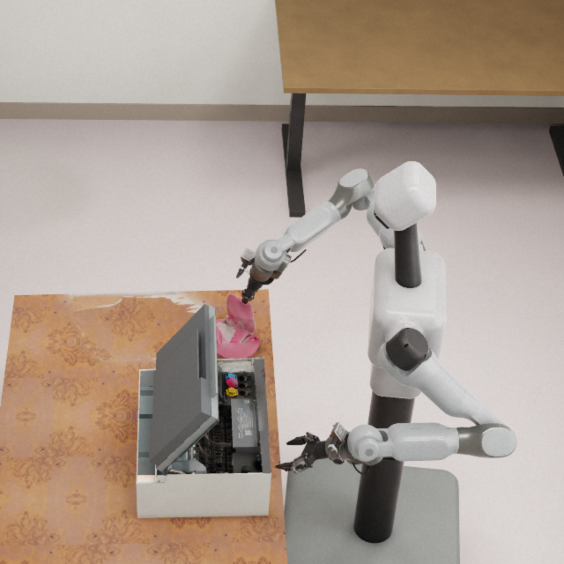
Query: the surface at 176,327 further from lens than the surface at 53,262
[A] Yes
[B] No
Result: B
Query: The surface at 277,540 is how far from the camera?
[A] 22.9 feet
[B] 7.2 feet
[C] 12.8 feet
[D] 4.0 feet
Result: C
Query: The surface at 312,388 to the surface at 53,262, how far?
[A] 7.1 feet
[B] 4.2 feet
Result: B
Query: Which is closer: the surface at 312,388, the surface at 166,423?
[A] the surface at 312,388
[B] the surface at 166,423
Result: B
